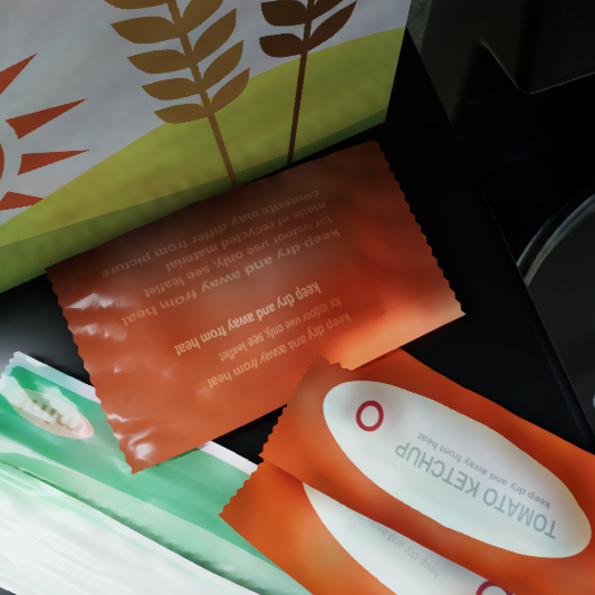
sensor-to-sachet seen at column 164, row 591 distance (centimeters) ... 18
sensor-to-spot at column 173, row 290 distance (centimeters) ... 19
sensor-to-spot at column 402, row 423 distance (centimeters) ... 18
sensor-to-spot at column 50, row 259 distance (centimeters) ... 19
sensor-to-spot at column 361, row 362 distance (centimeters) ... 19
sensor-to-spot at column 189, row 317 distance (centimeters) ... 19
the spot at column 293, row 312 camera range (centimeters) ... 19
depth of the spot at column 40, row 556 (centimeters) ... 18
